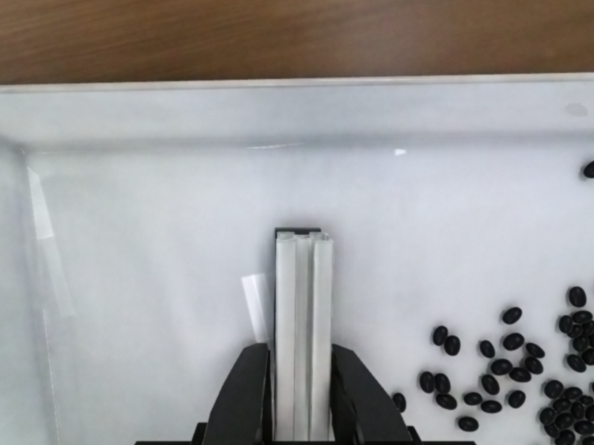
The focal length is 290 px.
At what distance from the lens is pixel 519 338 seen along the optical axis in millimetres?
129

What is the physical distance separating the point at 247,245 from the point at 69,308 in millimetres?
83

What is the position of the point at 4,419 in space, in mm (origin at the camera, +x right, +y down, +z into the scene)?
(-117, 79, 111)

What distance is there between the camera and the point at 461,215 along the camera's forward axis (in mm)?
124

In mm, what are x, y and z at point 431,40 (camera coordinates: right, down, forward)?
(54, -73, 115)

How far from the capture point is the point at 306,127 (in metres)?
0.105

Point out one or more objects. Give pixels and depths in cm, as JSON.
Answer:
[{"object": "silver aluminium profile bar", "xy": [296, 376], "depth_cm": 11.0}]

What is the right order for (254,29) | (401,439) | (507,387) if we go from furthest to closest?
(507,387)
(254,29)
(401,439)

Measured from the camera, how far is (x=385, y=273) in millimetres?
126

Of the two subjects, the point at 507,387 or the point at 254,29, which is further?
the point at 507,387

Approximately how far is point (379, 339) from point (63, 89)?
5.81 inches

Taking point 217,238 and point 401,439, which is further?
point 217,238

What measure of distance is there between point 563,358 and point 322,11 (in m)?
0.182

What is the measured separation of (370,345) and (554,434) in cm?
9.1

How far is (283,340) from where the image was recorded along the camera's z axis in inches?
3.99

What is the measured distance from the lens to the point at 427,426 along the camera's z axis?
0.139m

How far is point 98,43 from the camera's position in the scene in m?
0.108

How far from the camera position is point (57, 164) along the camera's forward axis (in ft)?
0.366
